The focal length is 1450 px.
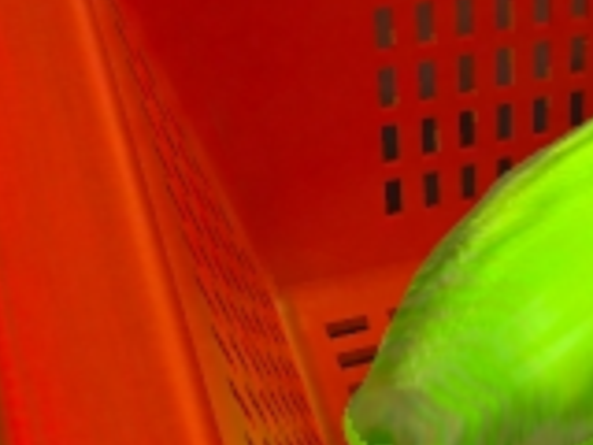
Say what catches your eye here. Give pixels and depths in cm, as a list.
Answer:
- green bitter melon (572, 372): 20.8 cm

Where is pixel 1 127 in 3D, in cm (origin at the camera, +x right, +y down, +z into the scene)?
(-3.0, -1.0, 15.5)

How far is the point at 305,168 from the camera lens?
0.856 feet

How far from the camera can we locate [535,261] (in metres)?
0.216

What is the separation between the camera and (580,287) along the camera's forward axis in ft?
0.698

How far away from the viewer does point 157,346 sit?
13.5 cm

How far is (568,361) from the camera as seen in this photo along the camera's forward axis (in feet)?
0.682

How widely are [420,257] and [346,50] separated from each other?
0.048 meters

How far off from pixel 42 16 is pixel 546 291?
8.5cm

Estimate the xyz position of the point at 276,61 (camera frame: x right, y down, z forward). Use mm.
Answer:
(-3, -27, 249)

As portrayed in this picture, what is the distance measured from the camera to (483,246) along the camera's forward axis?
221mm

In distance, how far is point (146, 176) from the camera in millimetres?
155

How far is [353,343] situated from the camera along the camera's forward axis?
26.3cm
